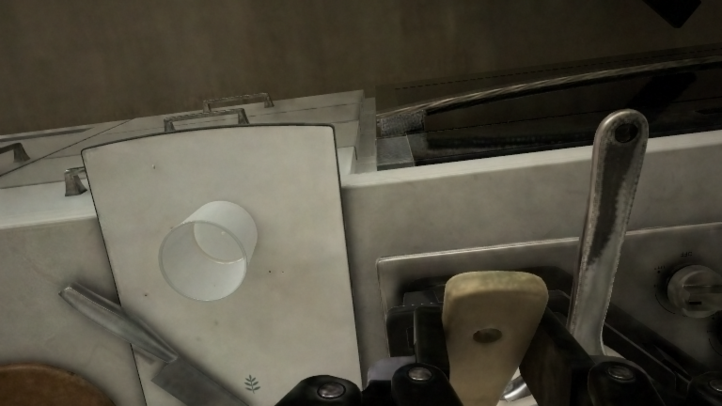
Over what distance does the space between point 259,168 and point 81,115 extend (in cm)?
114.9

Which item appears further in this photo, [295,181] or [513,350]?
[295,181]

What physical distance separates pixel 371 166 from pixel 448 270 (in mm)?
223

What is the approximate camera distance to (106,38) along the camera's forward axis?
137.0cm

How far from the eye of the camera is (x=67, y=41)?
4.511ft

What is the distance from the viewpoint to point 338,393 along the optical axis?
0.376 feet

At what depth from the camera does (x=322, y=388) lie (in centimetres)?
11.6

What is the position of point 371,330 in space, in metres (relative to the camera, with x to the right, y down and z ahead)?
(0.010, 0.120, 0.536)

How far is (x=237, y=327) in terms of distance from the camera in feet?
1.732

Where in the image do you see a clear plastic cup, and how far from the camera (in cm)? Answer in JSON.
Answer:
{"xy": [217, 233], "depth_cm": 49.6}

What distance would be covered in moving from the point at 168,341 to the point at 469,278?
0.459 m

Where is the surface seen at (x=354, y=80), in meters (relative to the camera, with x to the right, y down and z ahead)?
(-0.015, -0.299, 1.388)

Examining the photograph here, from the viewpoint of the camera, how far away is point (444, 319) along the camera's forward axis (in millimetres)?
150

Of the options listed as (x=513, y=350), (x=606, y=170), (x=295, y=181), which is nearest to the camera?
(x=513, y=350)

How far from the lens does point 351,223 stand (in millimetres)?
503

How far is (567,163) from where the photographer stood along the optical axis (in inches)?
18.95

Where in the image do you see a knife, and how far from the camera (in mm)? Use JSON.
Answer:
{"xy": [89, 305], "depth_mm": 509}

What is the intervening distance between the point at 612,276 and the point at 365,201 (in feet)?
0.717

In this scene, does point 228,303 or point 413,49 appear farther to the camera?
point 413,49
